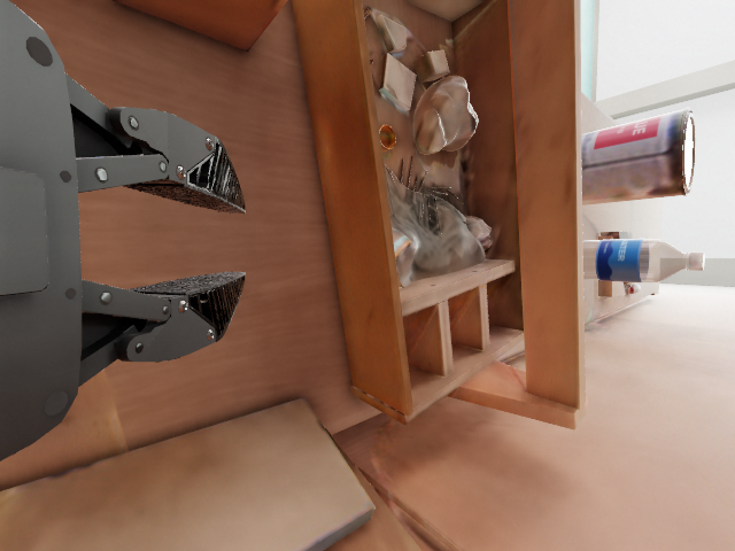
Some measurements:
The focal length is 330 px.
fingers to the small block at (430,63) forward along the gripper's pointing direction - 9.5 in
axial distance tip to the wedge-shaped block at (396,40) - 8.7 in
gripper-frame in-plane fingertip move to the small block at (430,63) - Right: 5.3 in / up: 8.8 in
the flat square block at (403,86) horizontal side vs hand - Right
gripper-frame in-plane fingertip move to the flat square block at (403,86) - Right: 4.0 in / up: 7.6 in
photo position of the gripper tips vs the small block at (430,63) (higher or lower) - Lower
